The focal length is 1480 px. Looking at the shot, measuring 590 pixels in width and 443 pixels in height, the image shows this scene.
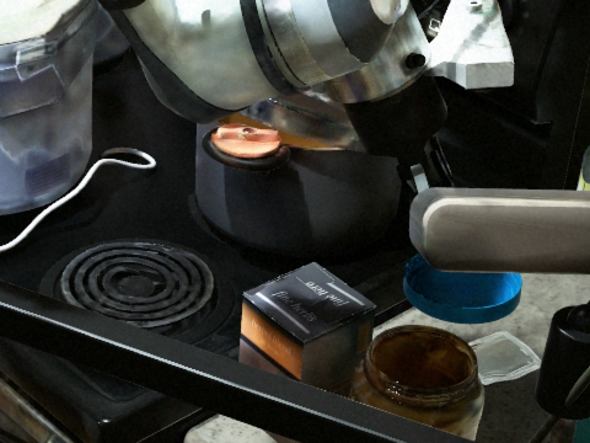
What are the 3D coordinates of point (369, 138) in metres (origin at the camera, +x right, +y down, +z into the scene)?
(0.058, -0.065, 1.153)

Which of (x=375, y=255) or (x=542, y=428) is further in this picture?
(x=375, y=255)

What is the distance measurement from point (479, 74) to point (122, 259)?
50.9 centimetres

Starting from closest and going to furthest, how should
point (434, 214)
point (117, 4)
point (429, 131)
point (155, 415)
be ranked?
point (434, 214)
point (117, 4)
point (429, 131)
point (155, 415)

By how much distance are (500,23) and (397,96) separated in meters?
0.104

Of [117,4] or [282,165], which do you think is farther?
[282,165]

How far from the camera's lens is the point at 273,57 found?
1.008 m

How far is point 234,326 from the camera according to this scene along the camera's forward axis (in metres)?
1.410

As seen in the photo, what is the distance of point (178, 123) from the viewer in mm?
1736

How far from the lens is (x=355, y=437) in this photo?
2.209ft

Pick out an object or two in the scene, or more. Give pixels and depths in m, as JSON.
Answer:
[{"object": "burner element", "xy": [130, 295], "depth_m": 1.425}]

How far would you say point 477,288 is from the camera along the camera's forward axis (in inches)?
47.45

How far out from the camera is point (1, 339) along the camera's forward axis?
1.358 metres

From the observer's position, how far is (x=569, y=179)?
1.709 metres

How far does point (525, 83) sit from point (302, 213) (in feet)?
0.901

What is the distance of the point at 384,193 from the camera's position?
4.903 ft

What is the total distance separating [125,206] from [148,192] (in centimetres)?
3.7

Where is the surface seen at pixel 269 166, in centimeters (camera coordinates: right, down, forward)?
(-2.4, -5.1, 138.1)
